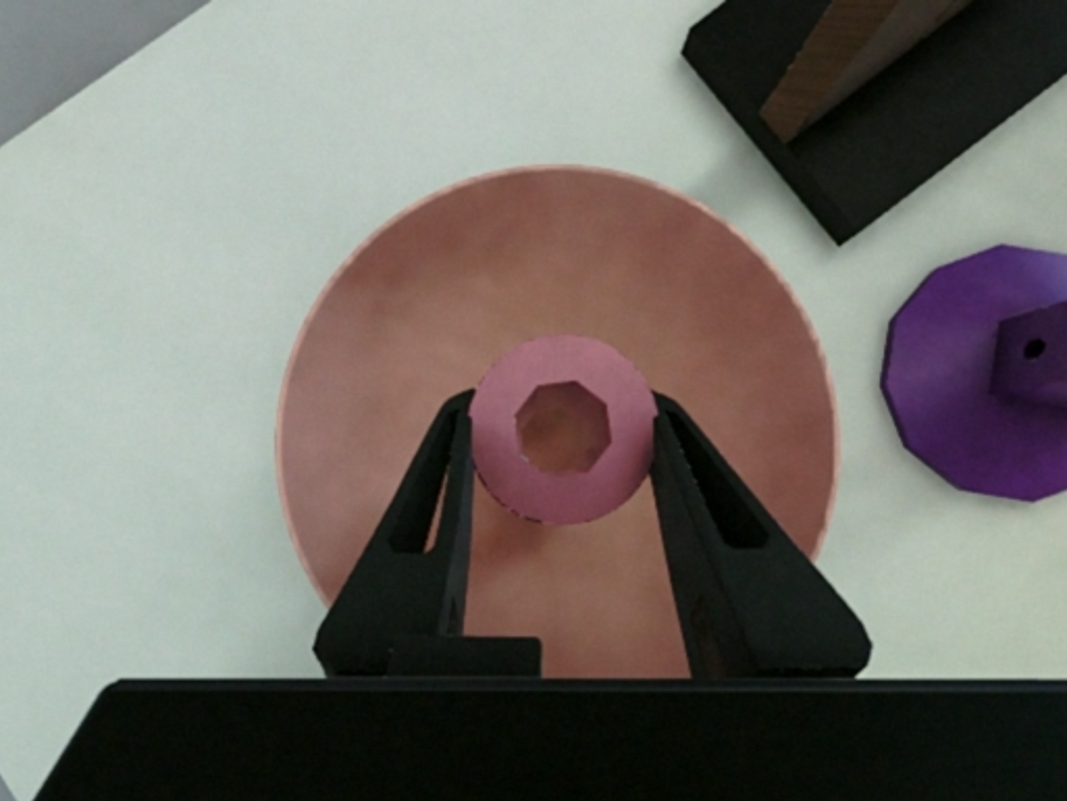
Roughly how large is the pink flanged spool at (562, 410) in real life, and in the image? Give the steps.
Real size ≈ 4.3 cm
Edges: (562, 335), (562, 523)
Size in the image = 523 − 335 = 188 px
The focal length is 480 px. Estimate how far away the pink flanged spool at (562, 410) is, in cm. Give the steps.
Distance from the camera = focal length × real size ÷ size in the image = 480 × 4.3 ÷ 188 = 11.0 cm
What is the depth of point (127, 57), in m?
0.211
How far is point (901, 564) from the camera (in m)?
0.191
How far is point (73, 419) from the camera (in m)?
0.200
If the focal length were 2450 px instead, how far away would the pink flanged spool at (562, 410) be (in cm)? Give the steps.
Distance from the camera = focal length × real size ÷ size in the image = 2450 × 4.3 ÷ 188 = 56.0 cm
